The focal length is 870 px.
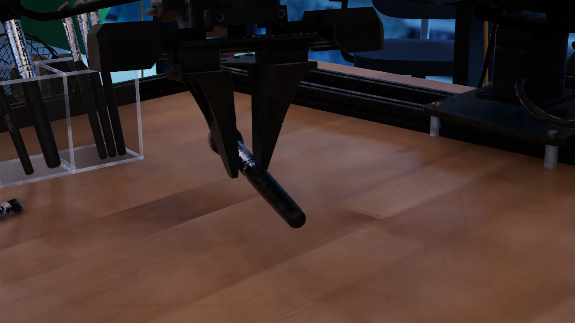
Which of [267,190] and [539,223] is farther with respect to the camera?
[539,223]

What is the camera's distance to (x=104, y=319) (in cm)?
44.5

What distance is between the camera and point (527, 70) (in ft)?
2.264

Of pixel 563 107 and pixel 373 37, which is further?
pixel 563 107

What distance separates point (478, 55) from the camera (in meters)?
2.445

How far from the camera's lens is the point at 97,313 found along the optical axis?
451mm

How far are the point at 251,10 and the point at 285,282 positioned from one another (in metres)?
0.161

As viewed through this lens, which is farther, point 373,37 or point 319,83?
point 319,83

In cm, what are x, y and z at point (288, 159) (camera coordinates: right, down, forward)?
(0.1, -0.2, 70.0)

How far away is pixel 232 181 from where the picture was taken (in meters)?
0.649

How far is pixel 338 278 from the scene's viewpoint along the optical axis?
1.602ft

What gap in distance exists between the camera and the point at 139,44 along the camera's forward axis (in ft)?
1.615

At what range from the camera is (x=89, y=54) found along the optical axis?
531mm

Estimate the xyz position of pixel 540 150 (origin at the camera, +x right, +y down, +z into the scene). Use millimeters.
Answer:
(201, -9, 691)

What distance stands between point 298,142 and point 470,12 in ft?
5.737

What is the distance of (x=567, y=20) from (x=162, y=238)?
1.162 feet

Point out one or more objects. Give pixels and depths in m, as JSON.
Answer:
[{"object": "thick black brush", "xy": [287, 204], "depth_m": 0.484}]

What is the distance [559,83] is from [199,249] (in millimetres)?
347
